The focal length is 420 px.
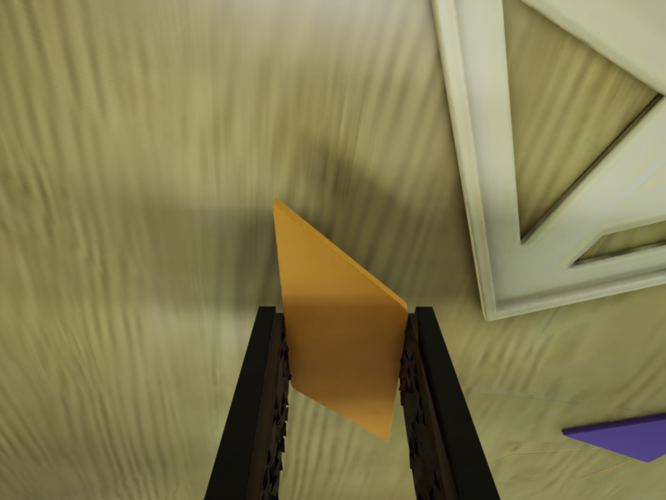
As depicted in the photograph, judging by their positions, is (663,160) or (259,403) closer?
(259,403)

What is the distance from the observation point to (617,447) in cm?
20.3

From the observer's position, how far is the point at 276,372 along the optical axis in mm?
89

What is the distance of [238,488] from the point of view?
6.9 cm

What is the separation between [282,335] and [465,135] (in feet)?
0.222

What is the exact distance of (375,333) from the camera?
102mm

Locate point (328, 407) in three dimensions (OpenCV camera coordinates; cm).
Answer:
(-0.1, 4.6, 12.1)

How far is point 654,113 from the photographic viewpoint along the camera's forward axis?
10.5 cm

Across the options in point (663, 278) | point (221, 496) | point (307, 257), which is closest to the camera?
point (221, 496)

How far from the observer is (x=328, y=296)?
3.73 inches

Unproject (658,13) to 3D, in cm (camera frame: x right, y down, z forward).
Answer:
(7.2, -5.2, 9.2)

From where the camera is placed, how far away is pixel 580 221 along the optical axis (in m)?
0.125

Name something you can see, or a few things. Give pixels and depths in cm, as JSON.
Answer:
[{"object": "purple medium triangle", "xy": [643, 430], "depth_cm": 19.4}, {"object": "orange parallelogram", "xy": [346, 346], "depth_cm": 10.5}]

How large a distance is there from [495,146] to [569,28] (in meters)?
0.030

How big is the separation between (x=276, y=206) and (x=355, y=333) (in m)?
0.040

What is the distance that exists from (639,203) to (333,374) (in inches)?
3.99

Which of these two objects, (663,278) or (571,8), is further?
(663,278)

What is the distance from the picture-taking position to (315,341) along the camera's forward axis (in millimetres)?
104
